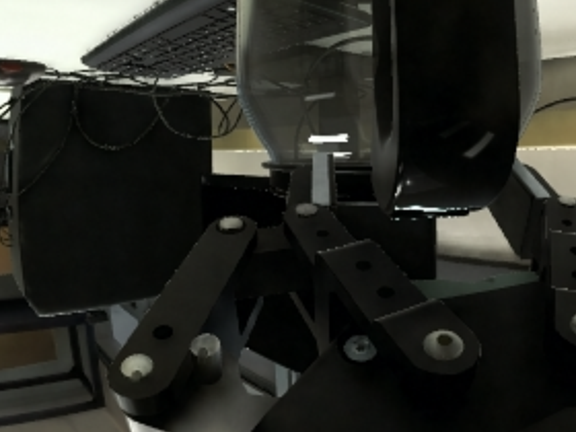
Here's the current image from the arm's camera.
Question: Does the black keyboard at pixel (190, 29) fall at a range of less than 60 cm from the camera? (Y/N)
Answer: Y

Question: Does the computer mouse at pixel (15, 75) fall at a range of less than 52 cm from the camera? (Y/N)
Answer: N

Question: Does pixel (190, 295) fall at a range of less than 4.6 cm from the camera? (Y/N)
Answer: N

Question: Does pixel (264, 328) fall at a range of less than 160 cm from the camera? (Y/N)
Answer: Y

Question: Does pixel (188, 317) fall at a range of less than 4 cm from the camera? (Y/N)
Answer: N

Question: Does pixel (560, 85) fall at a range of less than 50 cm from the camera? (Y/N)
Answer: N

